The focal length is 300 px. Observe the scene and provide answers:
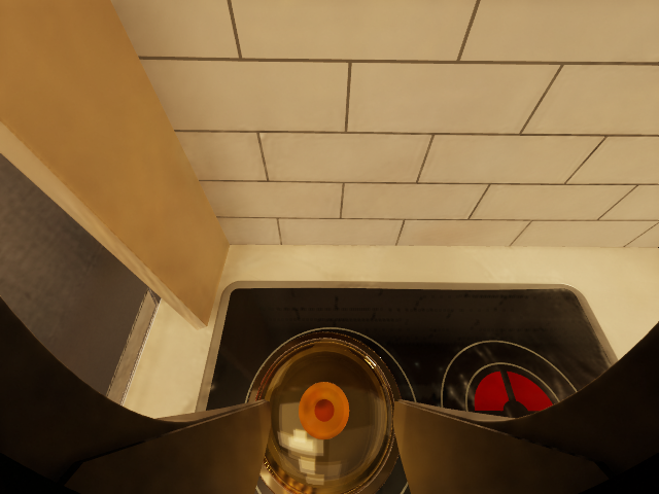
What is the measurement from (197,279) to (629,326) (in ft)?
1.021

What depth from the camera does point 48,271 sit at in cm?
29.8

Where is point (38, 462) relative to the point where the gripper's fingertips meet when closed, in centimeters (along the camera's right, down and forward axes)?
(-2.8, -4.3, -8.6)

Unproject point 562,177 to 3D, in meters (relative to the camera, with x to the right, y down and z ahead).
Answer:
(0.152, -0.045, 0.193)

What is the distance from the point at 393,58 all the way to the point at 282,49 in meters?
0.050

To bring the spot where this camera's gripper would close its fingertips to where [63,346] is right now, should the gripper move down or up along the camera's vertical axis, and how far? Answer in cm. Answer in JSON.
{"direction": "down", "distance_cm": 4.1}

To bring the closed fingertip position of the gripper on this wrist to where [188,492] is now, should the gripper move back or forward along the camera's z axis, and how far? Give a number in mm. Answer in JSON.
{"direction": "back", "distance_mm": 61}

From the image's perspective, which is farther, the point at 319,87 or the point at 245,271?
the point at 245,271

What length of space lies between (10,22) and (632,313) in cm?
36.5

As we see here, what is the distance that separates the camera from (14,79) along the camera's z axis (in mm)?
85

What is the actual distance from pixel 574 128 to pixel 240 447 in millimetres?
216

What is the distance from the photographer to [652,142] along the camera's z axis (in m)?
0.171

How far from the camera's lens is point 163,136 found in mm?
156

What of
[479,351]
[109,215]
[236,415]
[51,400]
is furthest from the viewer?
[479,351]

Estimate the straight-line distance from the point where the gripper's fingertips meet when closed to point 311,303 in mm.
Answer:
112

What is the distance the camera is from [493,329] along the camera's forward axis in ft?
0.694

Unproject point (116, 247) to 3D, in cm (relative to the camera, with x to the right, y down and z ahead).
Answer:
(-9.3, 0.0, 13.0)

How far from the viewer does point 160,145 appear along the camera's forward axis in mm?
153

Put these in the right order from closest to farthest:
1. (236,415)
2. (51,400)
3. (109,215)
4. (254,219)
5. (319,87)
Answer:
(51,400), (236,415), (109,215), (319,87), (254,219)

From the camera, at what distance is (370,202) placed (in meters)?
0.213

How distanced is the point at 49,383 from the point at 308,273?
0.702 ft

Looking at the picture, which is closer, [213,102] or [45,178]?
[45,178]

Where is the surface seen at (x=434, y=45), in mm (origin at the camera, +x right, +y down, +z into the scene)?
(46, -89, 131)

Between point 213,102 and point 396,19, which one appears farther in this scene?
point 213,102

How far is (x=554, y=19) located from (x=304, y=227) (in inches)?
7.09

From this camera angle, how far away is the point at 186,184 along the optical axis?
18.1cm

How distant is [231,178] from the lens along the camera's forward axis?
0.642ft
